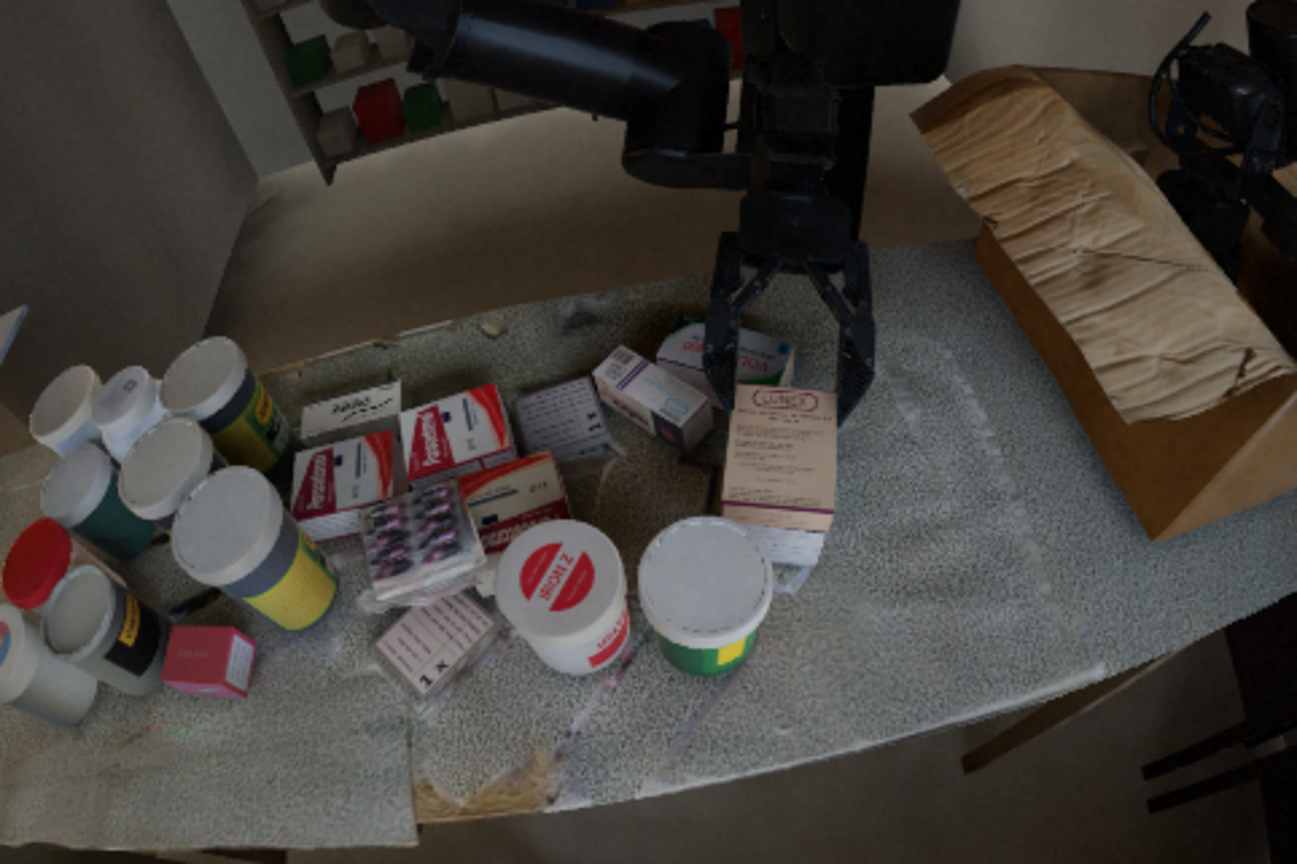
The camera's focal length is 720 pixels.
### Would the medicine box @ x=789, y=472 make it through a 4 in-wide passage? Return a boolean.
true

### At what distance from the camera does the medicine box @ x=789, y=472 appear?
That's 18.1 in.

